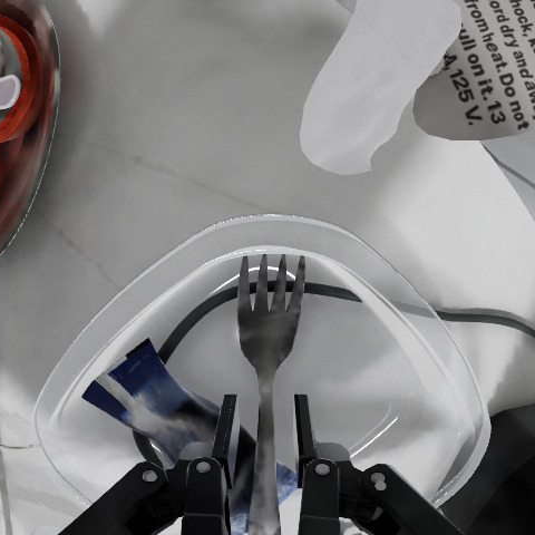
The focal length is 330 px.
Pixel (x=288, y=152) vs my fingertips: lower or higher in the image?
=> Pixel (x=288, y=152) is higher in the image.
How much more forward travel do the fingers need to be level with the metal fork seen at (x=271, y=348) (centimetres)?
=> 0.9 centimetres ahead.
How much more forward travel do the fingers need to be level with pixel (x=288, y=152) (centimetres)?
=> 2.3 centimetres ahead.
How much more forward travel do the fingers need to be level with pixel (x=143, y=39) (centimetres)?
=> 2.5 centimetres ahead.
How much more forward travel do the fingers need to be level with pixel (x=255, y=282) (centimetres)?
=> 1.0 centimetres ahead.
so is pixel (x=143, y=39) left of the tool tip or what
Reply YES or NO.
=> YES
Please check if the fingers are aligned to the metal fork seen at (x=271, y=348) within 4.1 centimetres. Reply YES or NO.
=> YES
